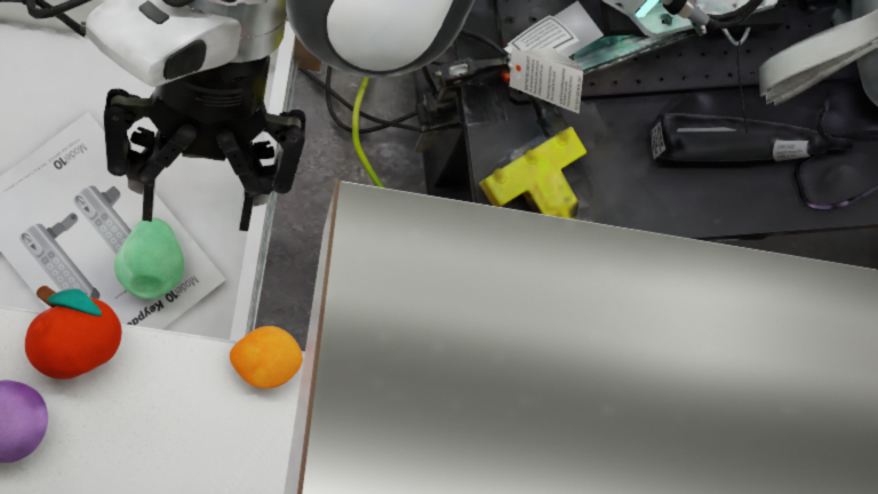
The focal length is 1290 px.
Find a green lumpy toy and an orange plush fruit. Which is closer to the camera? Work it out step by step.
Green lumpy toy: pixel (161, 268), depth ~ 120.8 cm
Orange plush fruit: pixel (273, 347), depth ~ 106.5 cm
Compare the depths: 106.5 < 120.8
Closer to the camera: orange plush fruit
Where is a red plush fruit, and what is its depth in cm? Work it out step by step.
Pixel: (69, 321)
Edge pixels: (29, 324), (118, 346)
Apparent span = sqrt((118 - 29)**2 + (346 - 324)**2) = 92 px
Real span ~ 7.2 cm
Distance from the camera = focal length * real span / apparent span = 1290 * 7.2 / 92 = 101.0 cm
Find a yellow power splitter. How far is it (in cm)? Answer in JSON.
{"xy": [549, 191], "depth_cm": 128.9}
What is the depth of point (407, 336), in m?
0.433
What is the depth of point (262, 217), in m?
1.205
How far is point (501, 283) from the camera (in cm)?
46.2
